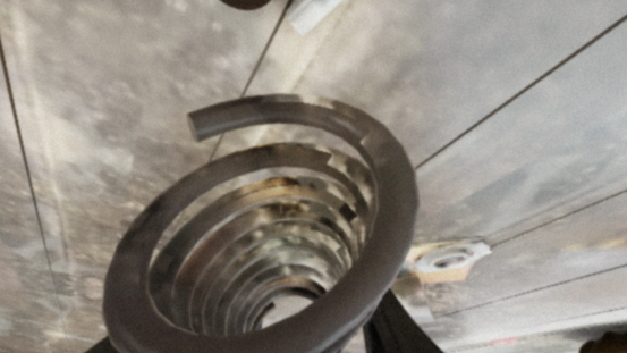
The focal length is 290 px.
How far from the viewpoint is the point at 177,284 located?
8.4 centimetres

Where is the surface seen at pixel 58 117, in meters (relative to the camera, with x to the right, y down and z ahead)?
(-0.245, -0.056, 0.272)

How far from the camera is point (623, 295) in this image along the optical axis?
52.9 centimetres

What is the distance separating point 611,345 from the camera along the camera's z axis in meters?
1.158

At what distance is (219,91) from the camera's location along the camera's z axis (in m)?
0.246

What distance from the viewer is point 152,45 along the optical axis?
21.8cm

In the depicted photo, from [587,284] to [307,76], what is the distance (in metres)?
0.586

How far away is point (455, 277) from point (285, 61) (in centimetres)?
44.8

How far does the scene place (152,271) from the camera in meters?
0.071

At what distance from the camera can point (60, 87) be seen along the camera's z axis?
248mm

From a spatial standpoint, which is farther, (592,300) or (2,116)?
(592,300)

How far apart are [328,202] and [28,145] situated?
37.7 centimetres

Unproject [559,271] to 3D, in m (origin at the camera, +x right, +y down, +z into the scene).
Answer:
(0.380, 0.148, 0.471)

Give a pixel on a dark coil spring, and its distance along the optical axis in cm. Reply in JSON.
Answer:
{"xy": [201, 339], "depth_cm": 4.4}

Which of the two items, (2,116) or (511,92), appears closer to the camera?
(511,92)

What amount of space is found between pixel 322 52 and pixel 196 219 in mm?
177

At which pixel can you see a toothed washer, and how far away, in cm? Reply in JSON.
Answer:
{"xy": [433, 258], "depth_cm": 42.3}

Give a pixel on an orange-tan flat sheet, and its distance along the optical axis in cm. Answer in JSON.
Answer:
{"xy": [408, 268], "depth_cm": 47.5}

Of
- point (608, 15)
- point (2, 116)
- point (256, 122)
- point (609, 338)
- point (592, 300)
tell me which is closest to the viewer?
point (256, 122)

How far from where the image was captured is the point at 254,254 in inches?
4.78
